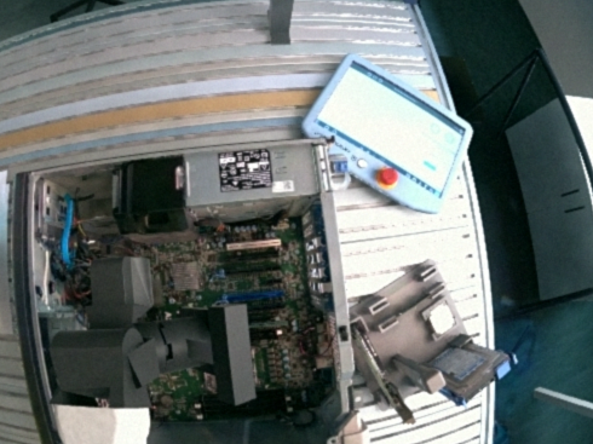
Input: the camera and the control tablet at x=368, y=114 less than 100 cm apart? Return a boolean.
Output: true
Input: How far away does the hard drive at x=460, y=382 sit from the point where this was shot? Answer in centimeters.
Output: about 43.4 cm
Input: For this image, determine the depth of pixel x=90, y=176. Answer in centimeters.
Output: about 40.6 cm
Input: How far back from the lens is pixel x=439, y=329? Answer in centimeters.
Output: about 55.4 cm
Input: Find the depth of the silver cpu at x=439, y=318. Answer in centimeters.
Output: about 55.7 cm
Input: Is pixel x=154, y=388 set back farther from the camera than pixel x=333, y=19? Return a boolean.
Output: false
